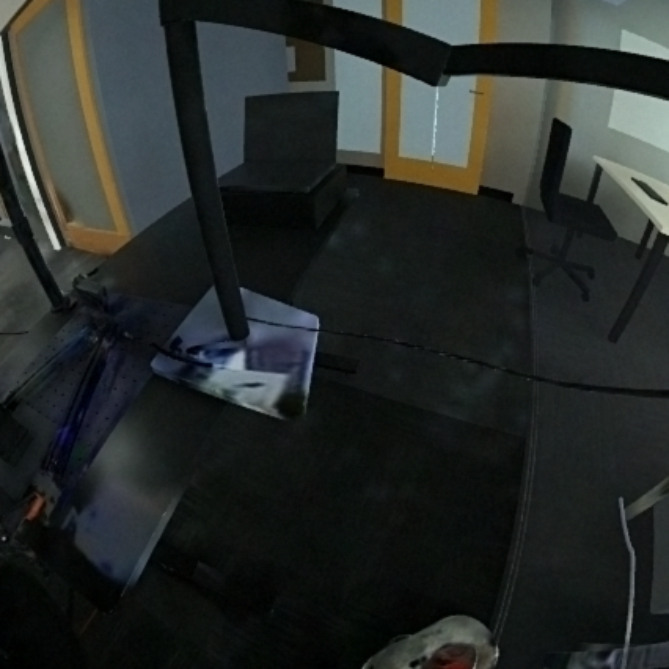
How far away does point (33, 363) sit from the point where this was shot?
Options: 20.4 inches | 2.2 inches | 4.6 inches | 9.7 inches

20.4 inches

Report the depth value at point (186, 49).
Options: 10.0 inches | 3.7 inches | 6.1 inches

10.0 inches

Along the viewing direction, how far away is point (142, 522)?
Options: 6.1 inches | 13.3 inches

13.3 inches

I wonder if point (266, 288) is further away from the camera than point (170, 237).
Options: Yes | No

No

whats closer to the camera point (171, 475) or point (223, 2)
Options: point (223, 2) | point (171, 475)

point (223, 2)

